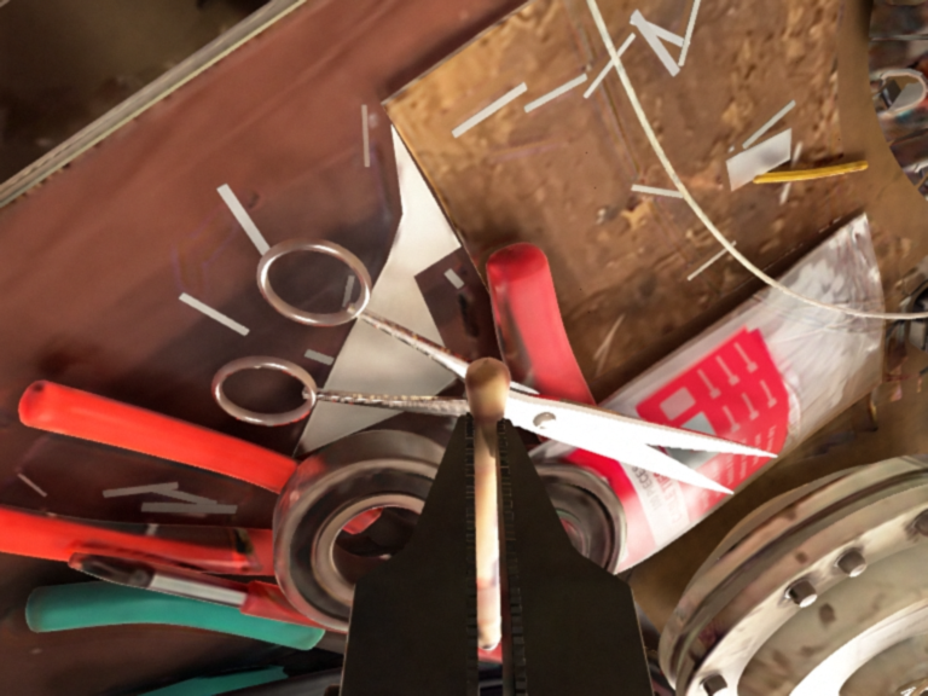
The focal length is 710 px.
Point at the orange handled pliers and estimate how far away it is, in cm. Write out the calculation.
Location: (196, 441)
Endpoints: (155, 455), (166, 414)
Size in the image = sqrt((166 - 155)^2 + (455 - 414)^2) = 42 px
Real size: about 1.1 cm
Distance = focal length * real size / size in the image = 710 * 1.1 / 42 = 18.6 cm
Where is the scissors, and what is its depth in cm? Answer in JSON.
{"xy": [532, 404], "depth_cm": 20.8}
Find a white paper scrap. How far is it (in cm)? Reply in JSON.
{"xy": [389, 300], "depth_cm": 19.5}
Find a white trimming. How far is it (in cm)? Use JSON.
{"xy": [238, 209], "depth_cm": 16.7}
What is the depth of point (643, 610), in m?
0.345
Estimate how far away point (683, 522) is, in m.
0.278
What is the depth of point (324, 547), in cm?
19.9
